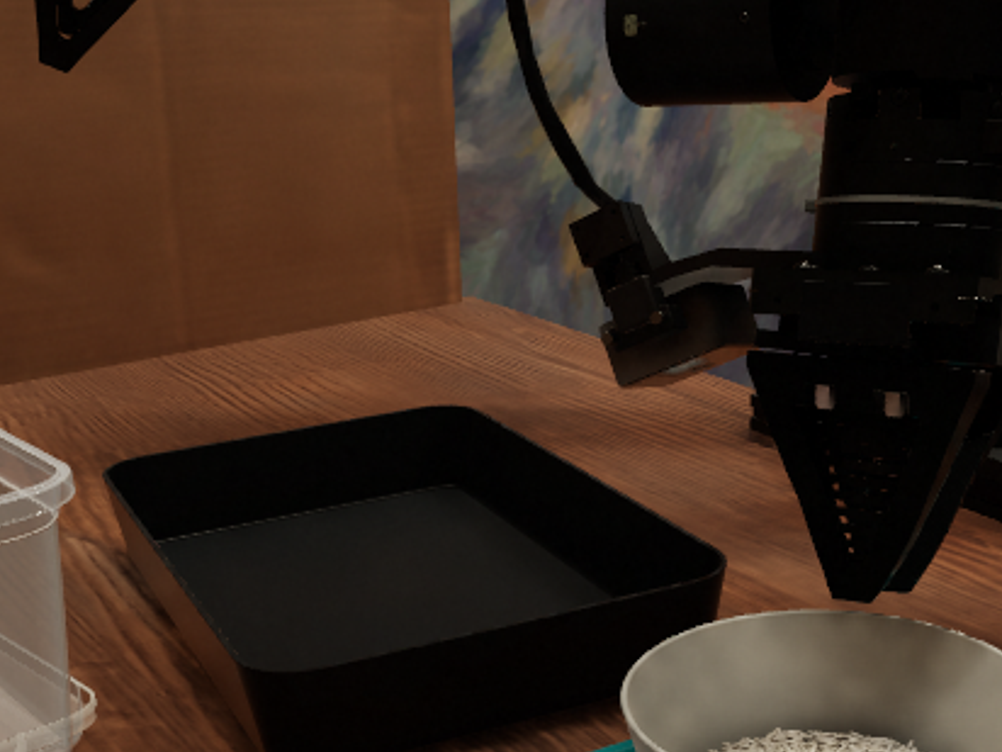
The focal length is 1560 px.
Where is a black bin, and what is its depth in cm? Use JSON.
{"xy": [310, 558], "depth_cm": 71.3}
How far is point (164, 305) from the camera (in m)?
1.098
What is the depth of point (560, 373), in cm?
100.0
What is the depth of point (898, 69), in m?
0.447
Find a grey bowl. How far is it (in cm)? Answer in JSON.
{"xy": [687, 714], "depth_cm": 48.8}
